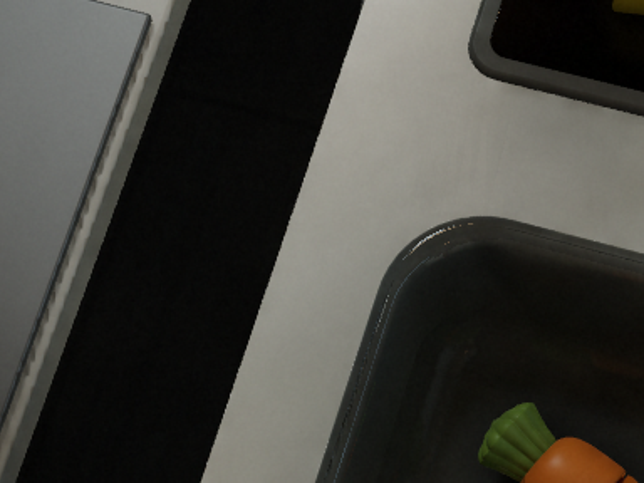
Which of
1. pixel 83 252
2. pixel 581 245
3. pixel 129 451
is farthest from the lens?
pixel 129 451

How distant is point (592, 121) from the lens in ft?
3.071

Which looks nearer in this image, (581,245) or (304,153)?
(581,245)

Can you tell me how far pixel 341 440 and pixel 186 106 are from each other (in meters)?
0.692

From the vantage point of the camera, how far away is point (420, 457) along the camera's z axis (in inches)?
37.63

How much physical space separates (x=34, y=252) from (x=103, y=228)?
3.8 cm

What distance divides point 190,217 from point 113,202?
17.37 inches

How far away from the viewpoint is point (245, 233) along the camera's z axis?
60.32 inches

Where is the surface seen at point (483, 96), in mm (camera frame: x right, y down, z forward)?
(61, -54, 944)

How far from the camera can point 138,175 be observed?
5.093 feet

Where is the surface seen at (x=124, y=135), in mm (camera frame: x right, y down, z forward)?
(-85, -46, 1092)

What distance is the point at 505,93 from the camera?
944mm

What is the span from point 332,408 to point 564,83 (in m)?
0.150

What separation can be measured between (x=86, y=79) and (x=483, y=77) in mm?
220

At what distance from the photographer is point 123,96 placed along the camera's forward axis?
1093 mm

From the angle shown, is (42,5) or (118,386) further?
(118,386)

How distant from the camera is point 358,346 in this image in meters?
0.915

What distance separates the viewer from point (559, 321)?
950mm

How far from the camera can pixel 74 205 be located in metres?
1.075

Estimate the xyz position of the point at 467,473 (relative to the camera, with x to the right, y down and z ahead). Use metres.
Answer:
(0.055, 0.088, 0.954)

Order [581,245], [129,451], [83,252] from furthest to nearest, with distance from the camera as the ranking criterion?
[129,451]
[83,252]
[581,245]

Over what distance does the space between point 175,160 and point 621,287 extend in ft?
2.196
